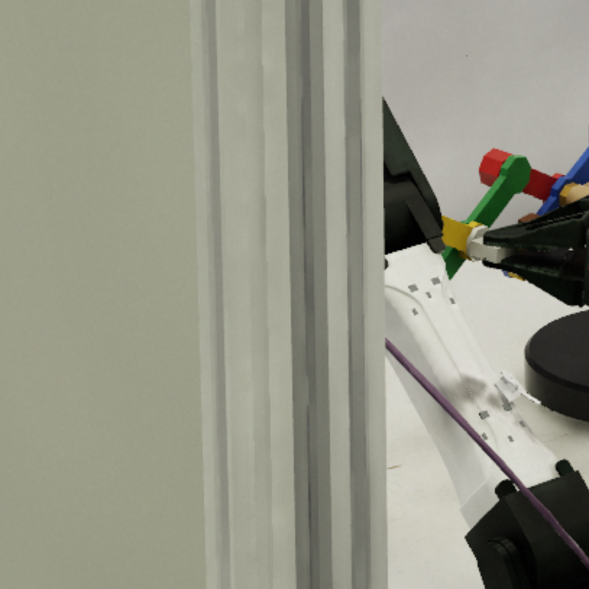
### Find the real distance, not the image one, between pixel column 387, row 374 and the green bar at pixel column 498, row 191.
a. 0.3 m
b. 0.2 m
a

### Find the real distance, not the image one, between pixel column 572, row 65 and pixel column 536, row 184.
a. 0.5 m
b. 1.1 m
a

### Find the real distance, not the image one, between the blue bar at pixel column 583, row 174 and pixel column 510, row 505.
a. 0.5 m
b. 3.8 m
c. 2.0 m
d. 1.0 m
a

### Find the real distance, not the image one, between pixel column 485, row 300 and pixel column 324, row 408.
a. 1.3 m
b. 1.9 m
a

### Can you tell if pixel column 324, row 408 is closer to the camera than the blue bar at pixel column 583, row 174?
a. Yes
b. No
a

